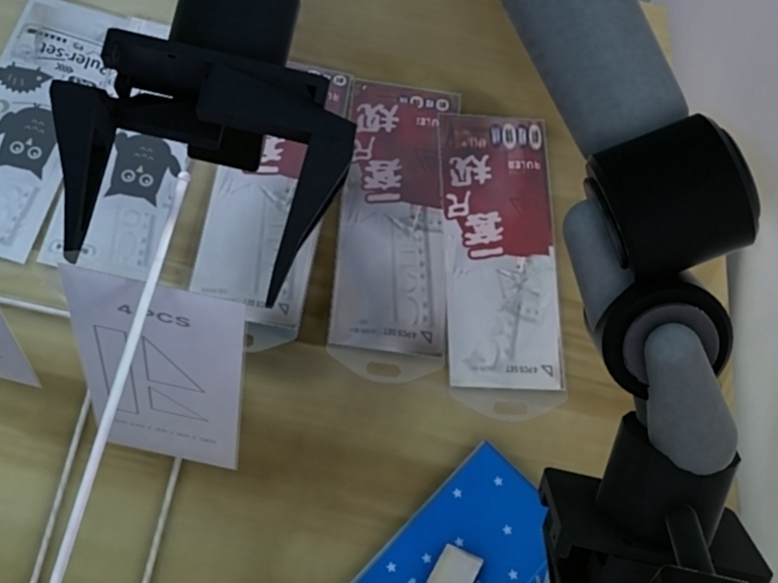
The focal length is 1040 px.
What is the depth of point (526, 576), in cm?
64.6
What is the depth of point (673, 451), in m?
0.471
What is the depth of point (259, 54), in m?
0.468
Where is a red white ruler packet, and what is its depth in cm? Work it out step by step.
Location: (489, 207)
Endpoints: (443, 268), (557, 263)
Size in the image = sqrt((557 - 443)^2 + (268 - 263)^2) = 114 px
Physical size: about 8.4 cm
Depth = focal length * physical size / size in the image = 1040 * 8.4 / 114 = 76.6 cm
